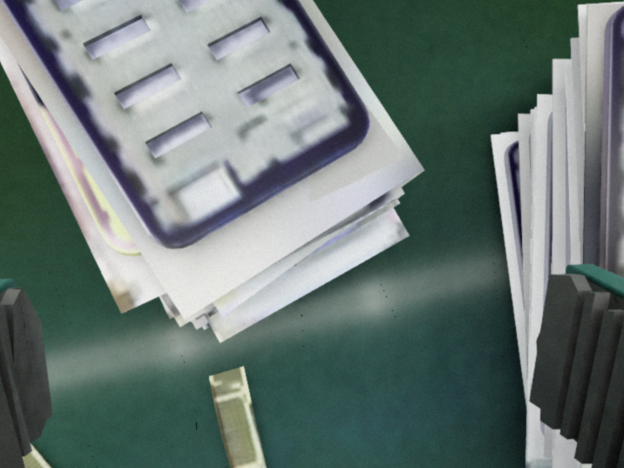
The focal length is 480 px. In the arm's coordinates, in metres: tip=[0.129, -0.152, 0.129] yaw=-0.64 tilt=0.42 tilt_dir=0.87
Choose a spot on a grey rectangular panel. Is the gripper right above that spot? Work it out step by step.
Grey rectangular panel: pixel (188, 57)
Going straight down, the gripper lands at: (286, 335)
Error right in the image ≈ -0.027 m
Error up in the image ≈ 0.083 m
Image right, in the arm's axes = (cos(yaw), sin(yaw)) = (cos(-0.64), sin(-0.64)) = (0.802, -0.597)
Image up, in the arm's axes = (-sin(yaw), cos(yaw)) = (0.597, 0.802)
Move = error right · image right + error up · image up = -0.027 · (0.802, -0.597) + 0.083 · (0.597, 0.802) = (0.028, 0.083) m
Target = tip + move = (0.129, -0.152) + (0.028, 0.083) = (0.157, -0.069) m
Length of the move = √(0.028² + 0.083²) = 0.088 m
Lined up (within 0.02 m)? 0.088 ≥ 0.02, so no
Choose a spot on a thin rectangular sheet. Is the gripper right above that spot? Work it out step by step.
Thin rectangular sheet: pixel (594, 137)
Going straight down, the gripper lands at: (286, 335)
Error right in the image ≈ 0.111 m
Error up in the image ≈ 0.068 m
Image right, in the arm's axes = (cos(yaw), sin(yaw)) = (cos(-0.64), sin(-0.64)) = (0.802, -0.597)
Image up, in the arm's axes = (-sin(yaw), cos(yaw)) = (0.597, 0.802)
Move = error right · image right + error up · image up = 0.111 · (0.802, -0.597) + 0.068 · (0.597, 0.802) = (0.130, -0.012) m
Target = tip + move = (0.129, -0.152) + (0.130, -0.012) = (0.259, -0.164) m
Length of the move = √(0.130² + (-0.012)²) = 0.131 m
Lined up (within 0.02 m)? 0.131 ≥ 0.02, so no
